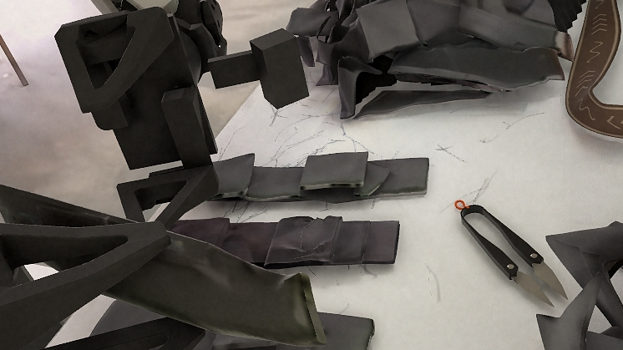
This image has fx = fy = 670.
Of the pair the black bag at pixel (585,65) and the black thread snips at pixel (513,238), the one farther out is the black bag.
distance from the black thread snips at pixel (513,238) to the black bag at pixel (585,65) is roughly 22.5 centimeters
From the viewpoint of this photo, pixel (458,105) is 62.7 centimeters away.
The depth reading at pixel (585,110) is 55.0 centimeters.
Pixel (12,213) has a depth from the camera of 32.7 centimeters.
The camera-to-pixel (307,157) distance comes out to 59.3 centimeters.
